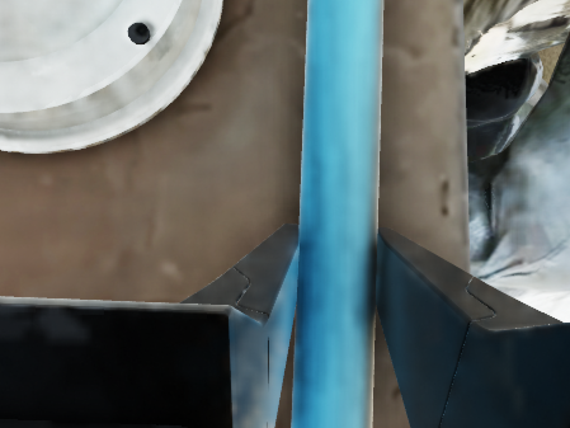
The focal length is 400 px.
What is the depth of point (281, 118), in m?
0.130
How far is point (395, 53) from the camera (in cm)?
13.4
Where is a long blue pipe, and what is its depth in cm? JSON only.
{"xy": [349, 135], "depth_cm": 9.7}
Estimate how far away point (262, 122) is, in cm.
12.9
